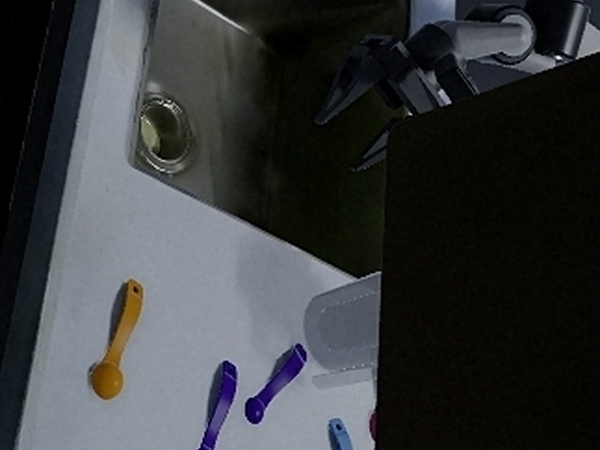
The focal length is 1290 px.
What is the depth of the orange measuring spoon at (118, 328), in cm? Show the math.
Physical span: about 11.0 cm
Edges: (102, 399), (131, 278)
Span in pixels = sqrt((131 - 102)^2 + (399 - 278)^2) = 124 px
Distance from the camera = focal length * physical span / span in pixels = 1290 * 11.0 / 124 = 114.4 cm
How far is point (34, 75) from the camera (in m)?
2.139
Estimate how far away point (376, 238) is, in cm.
145.4
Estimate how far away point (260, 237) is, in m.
1.263
